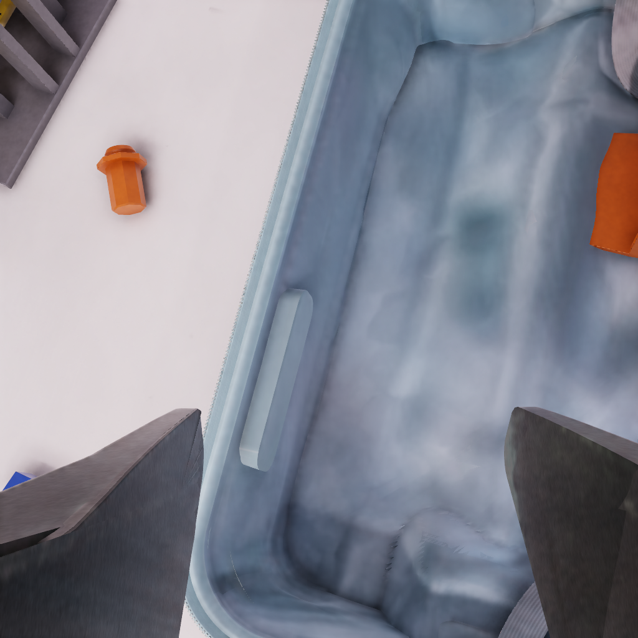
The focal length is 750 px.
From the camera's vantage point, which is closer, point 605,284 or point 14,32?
point 605,284

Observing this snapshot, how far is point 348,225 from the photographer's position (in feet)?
1.530

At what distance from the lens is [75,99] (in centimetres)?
57.5

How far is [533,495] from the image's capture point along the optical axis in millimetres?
113

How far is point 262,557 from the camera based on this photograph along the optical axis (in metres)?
0.407

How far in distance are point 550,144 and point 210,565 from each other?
314 mm

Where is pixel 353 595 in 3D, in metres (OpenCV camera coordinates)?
(0.019, 0.154, 0.418)

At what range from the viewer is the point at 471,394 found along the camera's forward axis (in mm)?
433

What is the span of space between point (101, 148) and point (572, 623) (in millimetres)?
526

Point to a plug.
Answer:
(123,158)

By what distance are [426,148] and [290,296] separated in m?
0.167

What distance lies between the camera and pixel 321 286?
43.6cm

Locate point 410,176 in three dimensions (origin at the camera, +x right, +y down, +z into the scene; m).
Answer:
(0.059, -0.092, 0.486)

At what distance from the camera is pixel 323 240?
1.408 ft

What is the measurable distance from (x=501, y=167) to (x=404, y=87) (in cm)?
8.8

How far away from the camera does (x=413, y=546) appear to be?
40.2 centimetres

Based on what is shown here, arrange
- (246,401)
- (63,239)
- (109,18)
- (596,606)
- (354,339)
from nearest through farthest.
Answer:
(596,606)
(246,401)
(354,339)
(63,239)
(109,18)

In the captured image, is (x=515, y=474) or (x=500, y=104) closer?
(x=515, y=474)
